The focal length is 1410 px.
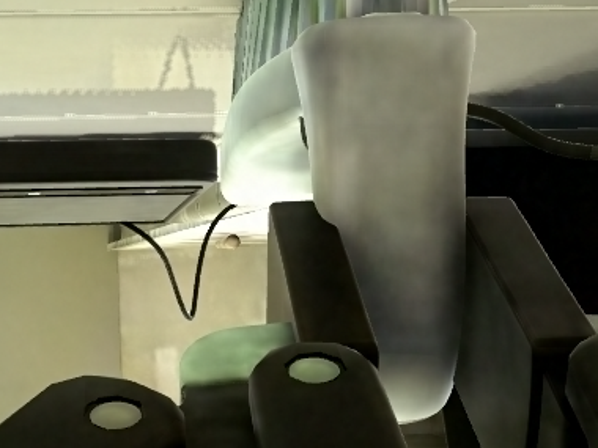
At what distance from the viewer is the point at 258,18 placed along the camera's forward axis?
0.20 m

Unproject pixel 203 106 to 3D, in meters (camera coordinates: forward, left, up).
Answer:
(0.375, 0.025, 0.031)

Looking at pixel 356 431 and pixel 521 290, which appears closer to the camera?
pixel 356 431

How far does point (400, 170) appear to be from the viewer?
0.16 meters

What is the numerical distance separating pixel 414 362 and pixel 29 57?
142 mm

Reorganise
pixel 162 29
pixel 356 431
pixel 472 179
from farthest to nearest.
pixel 472 179, pixel 162 29, pixel 356 431

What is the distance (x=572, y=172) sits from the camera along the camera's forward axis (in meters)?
0.44

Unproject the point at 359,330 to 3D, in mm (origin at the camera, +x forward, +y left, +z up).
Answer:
(138, -6, -10)

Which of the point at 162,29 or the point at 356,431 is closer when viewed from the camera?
the point at 356,431

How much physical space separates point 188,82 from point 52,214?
24.2 centimetres

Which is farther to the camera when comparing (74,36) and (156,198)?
(156,198)

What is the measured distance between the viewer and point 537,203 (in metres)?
0.43

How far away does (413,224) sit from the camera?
15.8 cm

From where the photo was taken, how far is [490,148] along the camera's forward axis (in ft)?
1.43

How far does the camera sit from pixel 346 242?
0.16 metres

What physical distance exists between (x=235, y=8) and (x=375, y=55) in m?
0.09

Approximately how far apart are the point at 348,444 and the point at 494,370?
0.129ft

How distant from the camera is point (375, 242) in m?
0.16

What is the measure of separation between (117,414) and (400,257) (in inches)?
1.96

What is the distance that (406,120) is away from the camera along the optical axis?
0.517 ft

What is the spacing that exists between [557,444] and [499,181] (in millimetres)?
303

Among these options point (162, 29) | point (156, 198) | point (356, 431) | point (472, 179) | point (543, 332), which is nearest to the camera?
point (356, 431)

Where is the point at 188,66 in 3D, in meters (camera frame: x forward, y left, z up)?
(0.303, 0.024, 0.034)
